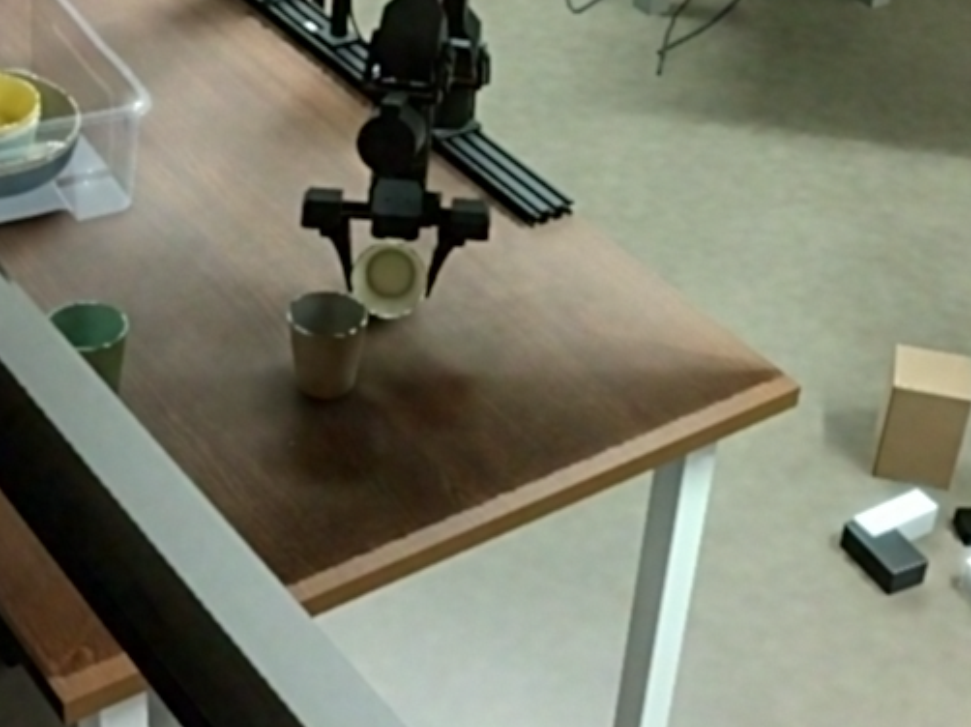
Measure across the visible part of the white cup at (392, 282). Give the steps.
True size ≈ 7.8 cm
Edge pixels: (363, 253), (415, 305)
Size in the image = √((415 − 363)² + (305 − 253)²) = 74 px
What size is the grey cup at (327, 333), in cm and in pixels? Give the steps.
True size ≈ 10.4 cm
Edge pixels: (327, 290), (327, 398)
Size in the image = 398 − 290 = 108 px
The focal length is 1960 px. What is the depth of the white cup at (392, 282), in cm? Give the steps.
Depth = focal length × true size ÷ size in the image = 1960 × 7.8 ÷ 74 = 206.6 cm
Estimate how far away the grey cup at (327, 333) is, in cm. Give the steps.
Depth = focal length × true size ÷ size in the image = 1960 × 10.4 ÷ 108 = 188.7 cm
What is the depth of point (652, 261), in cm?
349.7
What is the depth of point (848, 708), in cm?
263.1
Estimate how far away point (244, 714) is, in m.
1.037
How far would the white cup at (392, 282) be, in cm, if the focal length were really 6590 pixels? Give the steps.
Depth = focal length × true size ÷ size in the image = 6590 × 7.8 ÷ 74 = 694.6 cm
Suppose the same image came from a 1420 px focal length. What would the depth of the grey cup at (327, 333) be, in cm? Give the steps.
Depth = focal length × true size ÷ size in the image = 1420 × 10.4 ÷ 108 = 136.7 cm
